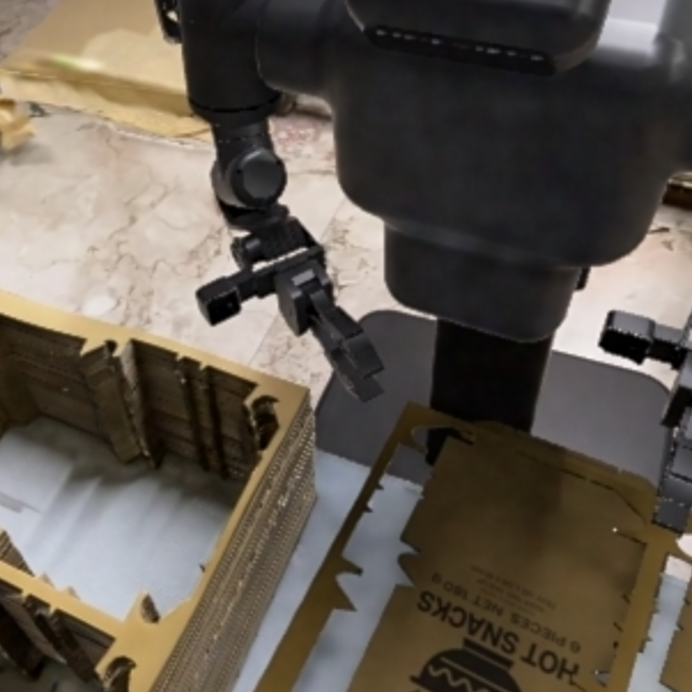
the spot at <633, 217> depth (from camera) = 0.615 m
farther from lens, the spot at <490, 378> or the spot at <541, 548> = the spot at <490, 378>
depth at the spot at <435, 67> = 0.556 m
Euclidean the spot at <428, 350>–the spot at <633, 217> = 0.939 m
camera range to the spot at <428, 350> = 1.547 m
